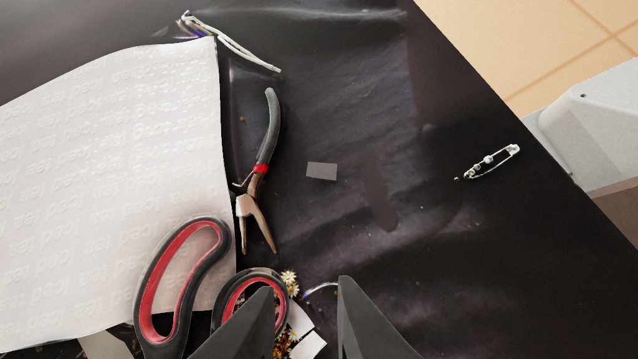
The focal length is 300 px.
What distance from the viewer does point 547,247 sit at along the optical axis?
0.549 feet

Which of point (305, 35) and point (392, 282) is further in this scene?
point (305, 35)

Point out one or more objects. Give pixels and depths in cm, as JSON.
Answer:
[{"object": "white paper scrap", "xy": [296, 320], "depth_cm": 17.4}, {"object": "small grey rectangle", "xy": [318, 167], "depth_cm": 19.8}, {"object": "safety pin", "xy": [513, 150], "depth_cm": 18.2}, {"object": "off-white cord", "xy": [184, 18], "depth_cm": 24.3}, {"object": "grey handled pliers", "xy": [243, 209], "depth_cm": 19.5}, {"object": "black handled scissors", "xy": [141, 303], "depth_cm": 17.3}]

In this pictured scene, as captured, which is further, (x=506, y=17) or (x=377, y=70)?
(x=506, y=17)

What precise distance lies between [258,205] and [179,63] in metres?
0.133

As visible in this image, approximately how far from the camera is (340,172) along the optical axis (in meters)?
0.198

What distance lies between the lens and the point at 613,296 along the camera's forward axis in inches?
6.16

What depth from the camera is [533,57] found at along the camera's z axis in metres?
0.976

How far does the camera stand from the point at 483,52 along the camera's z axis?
39.69 inches

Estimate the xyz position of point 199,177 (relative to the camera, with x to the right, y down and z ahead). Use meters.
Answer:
(-0.081, -0.001, 0.201)

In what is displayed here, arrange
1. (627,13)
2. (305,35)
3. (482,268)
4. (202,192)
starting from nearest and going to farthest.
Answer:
1. (482,268)
2. (202,192)
3. (305,35)
4. (627,13)

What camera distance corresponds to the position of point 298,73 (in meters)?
0.224

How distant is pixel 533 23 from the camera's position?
1.008m

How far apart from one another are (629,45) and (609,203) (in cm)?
91.7

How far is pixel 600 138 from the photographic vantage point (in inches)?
21.40

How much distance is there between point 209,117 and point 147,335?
0.143m

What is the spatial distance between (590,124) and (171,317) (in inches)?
28.62

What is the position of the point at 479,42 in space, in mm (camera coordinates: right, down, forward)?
(553, -473, 1021)
